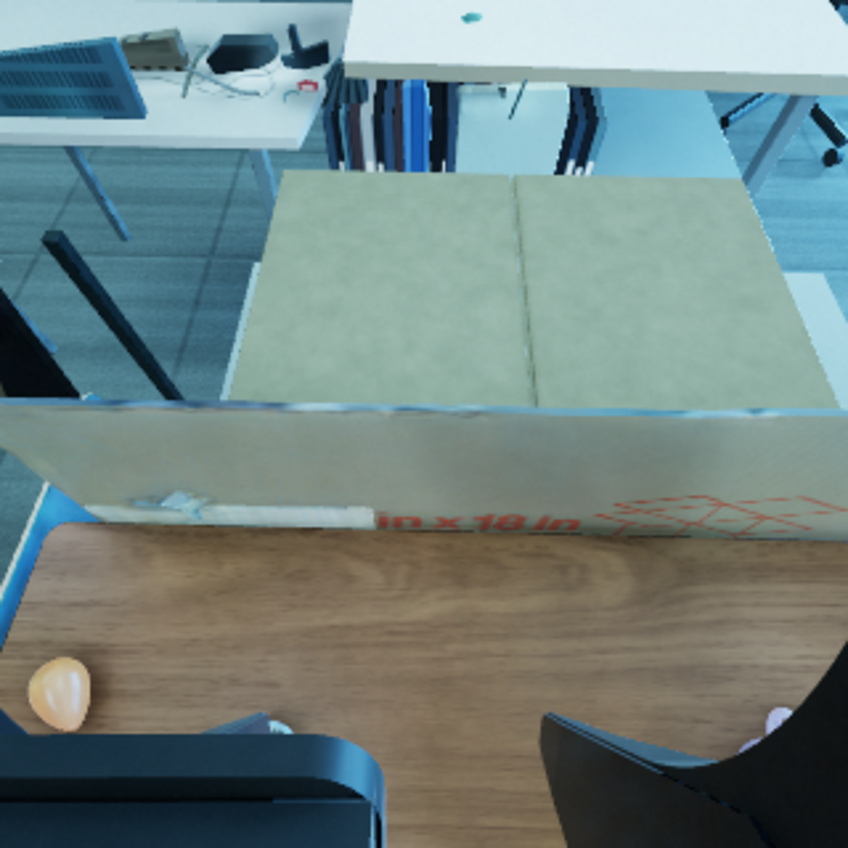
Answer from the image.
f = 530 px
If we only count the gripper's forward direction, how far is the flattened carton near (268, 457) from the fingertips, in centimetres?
Approx. 17.2 centimetres
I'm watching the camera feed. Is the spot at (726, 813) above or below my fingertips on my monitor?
Below
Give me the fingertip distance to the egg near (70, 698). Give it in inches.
Approx. 11.4 inches
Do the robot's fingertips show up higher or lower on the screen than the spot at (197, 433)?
Lower
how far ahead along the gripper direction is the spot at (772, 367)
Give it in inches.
Approx. 12.8 inches
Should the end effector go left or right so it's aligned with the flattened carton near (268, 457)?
Left
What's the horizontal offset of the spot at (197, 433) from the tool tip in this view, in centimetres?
11.2 centimetres to the left
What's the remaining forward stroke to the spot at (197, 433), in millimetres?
Approx. 156 millimetres
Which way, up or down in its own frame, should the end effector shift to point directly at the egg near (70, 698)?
Down
